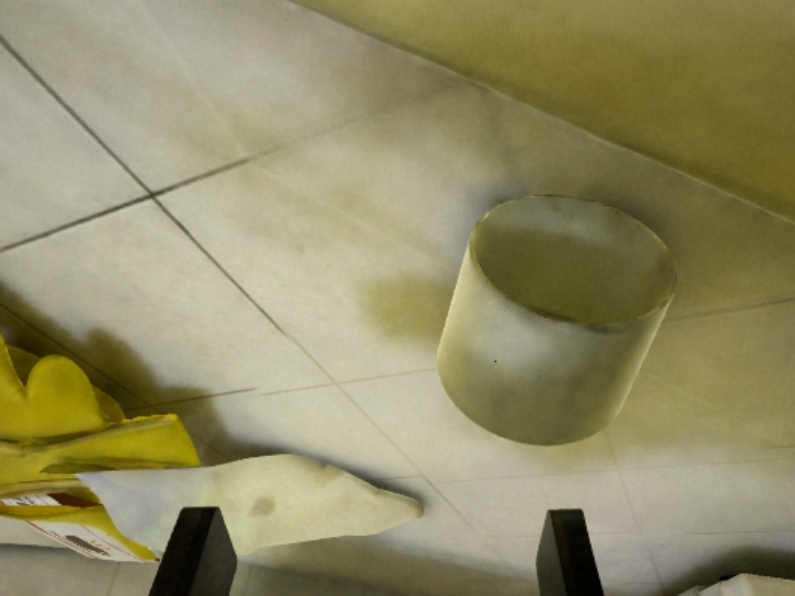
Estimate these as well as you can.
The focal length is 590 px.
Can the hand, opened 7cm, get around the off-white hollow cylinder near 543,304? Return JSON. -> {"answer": true}
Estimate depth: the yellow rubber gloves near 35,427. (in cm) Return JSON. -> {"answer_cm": 24.7}
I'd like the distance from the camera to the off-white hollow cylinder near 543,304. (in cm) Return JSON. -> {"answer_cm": 20.6}
